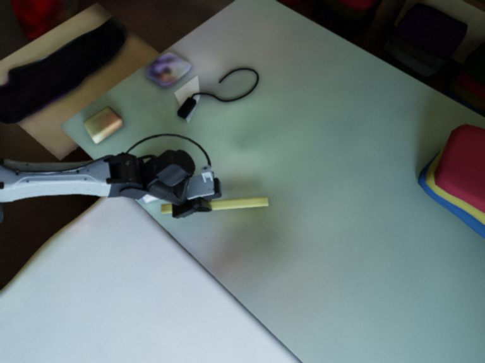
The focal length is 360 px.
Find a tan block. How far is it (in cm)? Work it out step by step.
Location: (100, 125)
Edges: (89, 133), (117, 114)
Span in the image = sqrt((117 - 89)**2 + (133 - 114)**2) = 34 px
Physical span ~ 9.7 cm
Depth = focal length * physical span / span in the image = 360 * 9.7 / 34 = 102.7 cm
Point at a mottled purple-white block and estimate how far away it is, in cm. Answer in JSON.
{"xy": [159, 74], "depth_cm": 115.0}
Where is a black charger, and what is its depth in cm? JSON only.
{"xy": [187, 106], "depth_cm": 108.1}
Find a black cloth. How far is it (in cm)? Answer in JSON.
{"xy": [66, 68], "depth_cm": 135.0}
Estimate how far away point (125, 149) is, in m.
1.027
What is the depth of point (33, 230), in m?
1.750
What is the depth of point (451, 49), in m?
1.668
